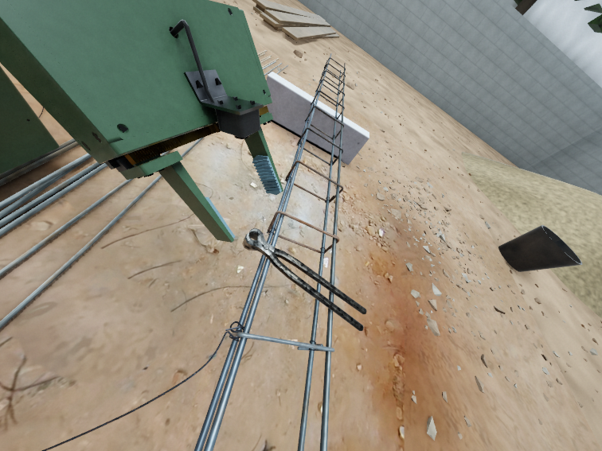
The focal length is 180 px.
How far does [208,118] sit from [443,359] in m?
0.964

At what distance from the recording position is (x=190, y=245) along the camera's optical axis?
0.495 meters

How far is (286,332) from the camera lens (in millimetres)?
485

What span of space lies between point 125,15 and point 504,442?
3.970 feet

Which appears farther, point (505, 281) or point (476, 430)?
point (505, 281)

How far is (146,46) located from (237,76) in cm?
6.8

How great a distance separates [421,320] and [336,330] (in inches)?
15.98

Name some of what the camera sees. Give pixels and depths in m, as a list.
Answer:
- grey rebar cage (255, 301): 0.250 m
- loose rebar bar (50, 156): 0.465 m

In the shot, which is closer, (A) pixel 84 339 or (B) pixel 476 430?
(A) pixel 84 339

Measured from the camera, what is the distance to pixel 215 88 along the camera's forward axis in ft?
0.445

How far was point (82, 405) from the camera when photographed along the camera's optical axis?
0.983 ft

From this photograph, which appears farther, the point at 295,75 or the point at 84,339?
the point at 295,75

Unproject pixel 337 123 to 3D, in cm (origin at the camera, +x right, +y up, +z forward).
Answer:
(19.6, 54.6, 94.3)

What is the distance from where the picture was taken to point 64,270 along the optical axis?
372mm

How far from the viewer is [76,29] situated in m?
0.081

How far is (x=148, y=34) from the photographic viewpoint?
10.2 cm

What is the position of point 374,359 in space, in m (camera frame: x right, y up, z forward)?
(0.227, -0.408, 0.540)

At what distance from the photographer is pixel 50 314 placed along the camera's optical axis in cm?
33.7
